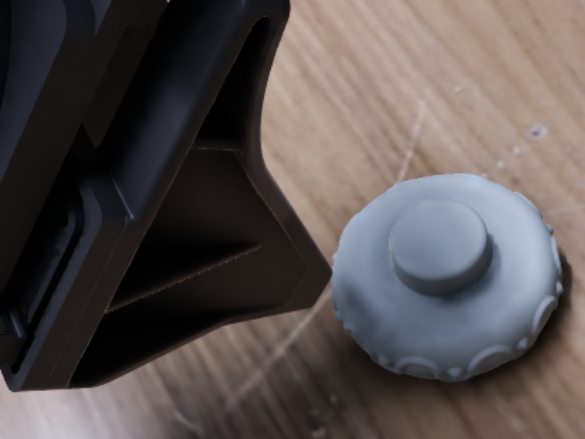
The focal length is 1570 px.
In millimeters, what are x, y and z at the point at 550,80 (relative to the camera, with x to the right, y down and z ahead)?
(76, -41, 463)

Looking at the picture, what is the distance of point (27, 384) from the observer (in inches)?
12.04

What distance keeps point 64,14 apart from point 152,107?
0.095 ft

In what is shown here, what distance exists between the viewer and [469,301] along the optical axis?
40.4cm

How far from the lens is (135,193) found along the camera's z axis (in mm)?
285

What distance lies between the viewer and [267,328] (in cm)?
43.2

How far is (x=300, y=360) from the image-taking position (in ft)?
1.392

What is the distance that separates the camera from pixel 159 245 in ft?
1.055

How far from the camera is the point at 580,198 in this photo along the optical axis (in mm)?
438

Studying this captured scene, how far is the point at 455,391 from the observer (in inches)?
16.16

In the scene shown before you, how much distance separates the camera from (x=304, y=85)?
1.573 feet

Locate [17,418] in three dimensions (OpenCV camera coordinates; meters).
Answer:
(-0.075, 0.054, 0.430)

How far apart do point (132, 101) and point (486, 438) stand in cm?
15.9

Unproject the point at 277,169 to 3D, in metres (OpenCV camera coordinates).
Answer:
(-0.004, -0.015, 0.463)
